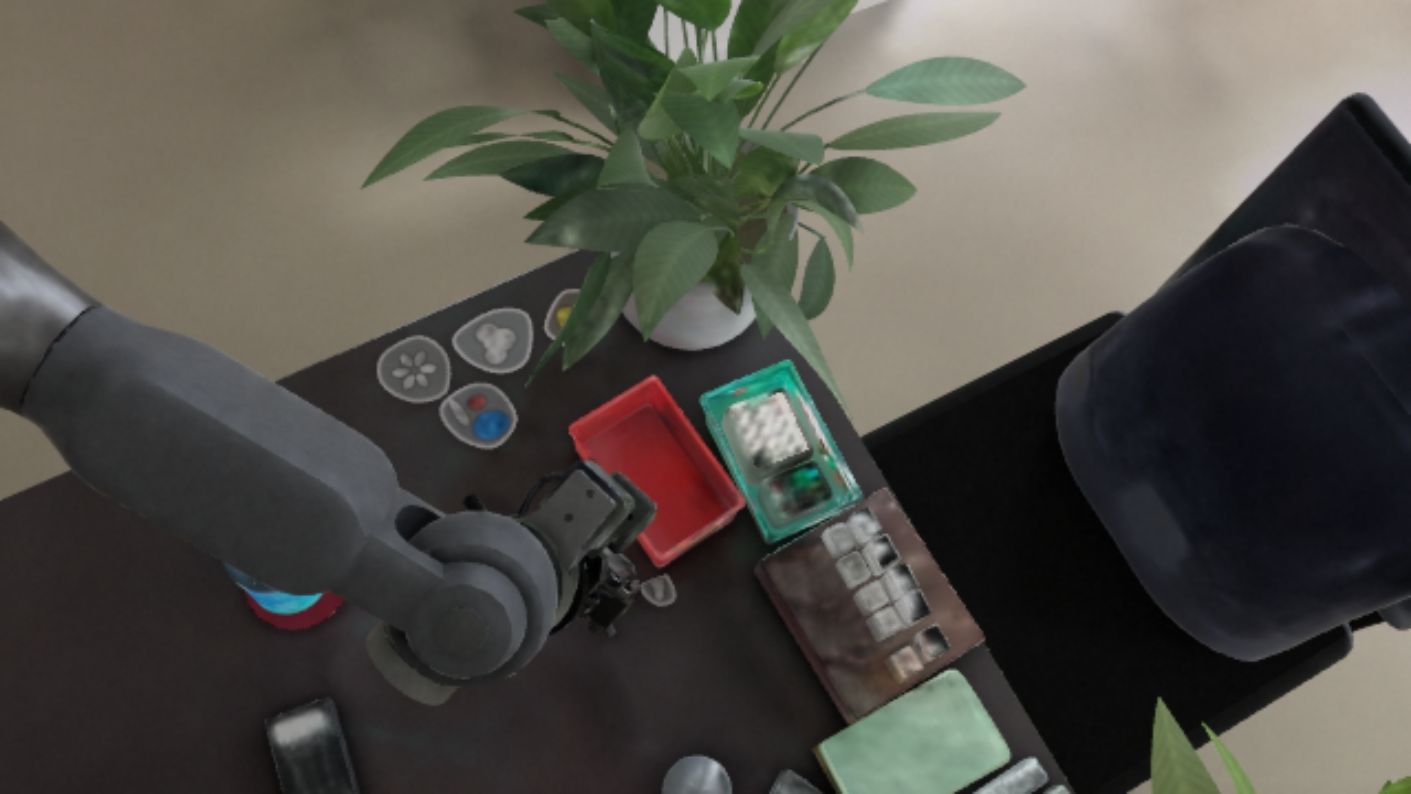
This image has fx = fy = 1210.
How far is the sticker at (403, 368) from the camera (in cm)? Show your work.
Real size ≈ 6.5 cm
Endpoints: (377, 368), (449, 368)
Apparent size = 449 - 377 = 72 px
Distance from the camera = focal length * real size / apparent size = 1210 * 6.5 / 72 = 109.2 cm
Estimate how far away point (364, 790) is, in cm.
98.9
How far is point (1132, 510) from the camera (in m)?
1.28
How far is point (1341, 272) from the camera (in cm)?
109.8
